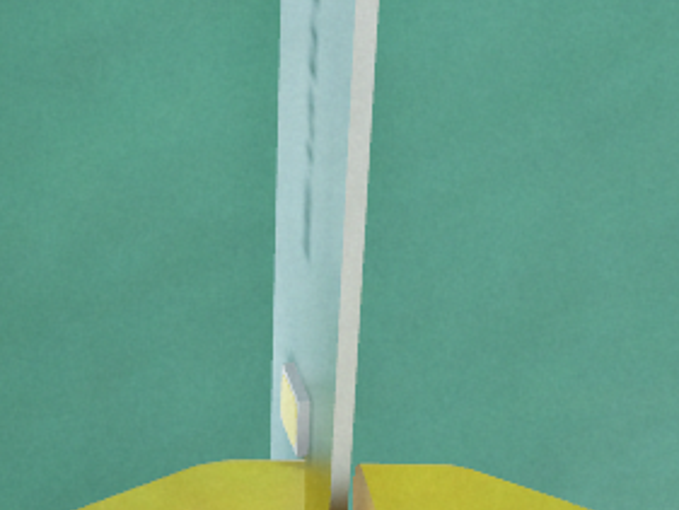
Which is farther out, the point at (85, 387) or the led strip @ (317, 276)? the point at (85, 387)
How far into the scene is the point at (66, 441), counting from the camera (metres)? about 0.137 m
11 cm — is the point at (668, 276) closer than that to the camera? no
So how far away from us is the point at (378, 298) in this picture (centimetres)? about 14.7 cm
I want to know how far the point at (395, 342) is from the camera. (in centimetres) about 15.2 cm
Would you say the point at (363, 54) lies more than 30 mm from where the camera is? yes
